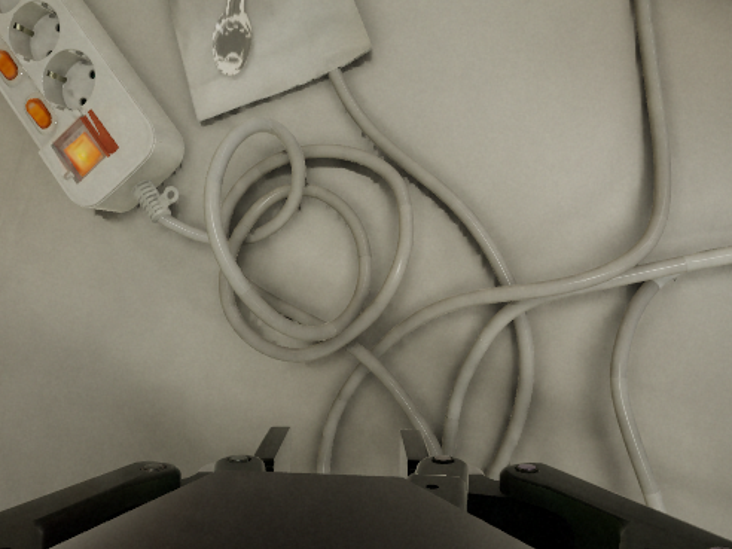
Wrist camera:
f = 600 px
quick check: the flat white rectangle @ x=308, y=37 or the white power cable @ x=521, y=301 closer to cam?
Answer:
The white power cable.
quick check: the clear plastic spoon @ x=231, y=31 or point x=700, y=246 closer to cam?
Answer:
Point x=700, y=246.
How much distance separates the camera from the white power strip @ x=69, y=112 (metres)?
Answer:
0.375 metres.
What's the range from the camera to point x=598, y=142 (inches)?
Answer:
13.3 inches.
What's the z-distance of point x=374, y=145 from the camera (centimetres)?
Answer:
36.9 centimetres.
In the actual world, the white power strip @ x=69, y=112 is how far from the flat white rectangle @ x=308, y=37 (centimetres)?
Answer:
15.7 centimetres.
